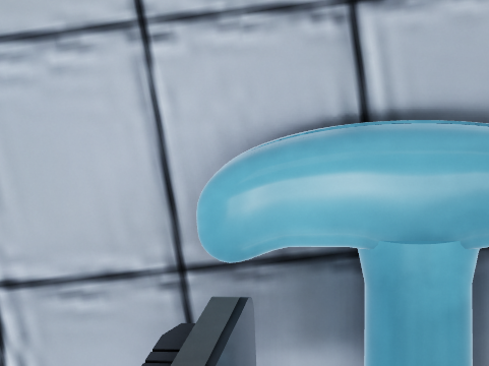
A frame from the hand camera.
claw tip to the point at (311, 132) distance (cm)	4.3
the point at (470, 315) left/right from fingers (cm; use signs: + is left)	-1.2
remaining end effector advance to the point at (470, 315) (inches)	0.2
